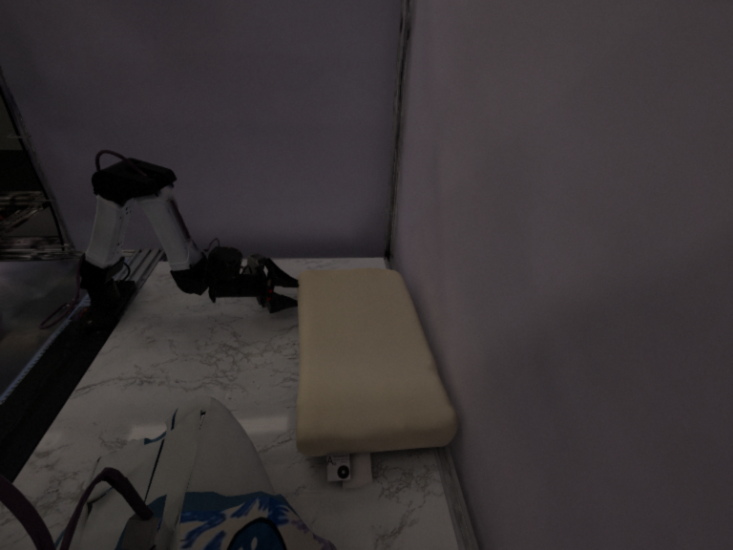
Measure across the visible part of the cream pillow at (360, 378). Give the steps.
Real span ≈ 27.2 cm
Edge pixels: (298, 378), (439, 378)
Span in the image = 439 − 298 = 141 px
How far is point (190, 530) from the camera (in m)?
0.369
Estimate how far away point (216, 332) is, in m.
0.981
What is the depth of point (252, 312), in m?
1.052
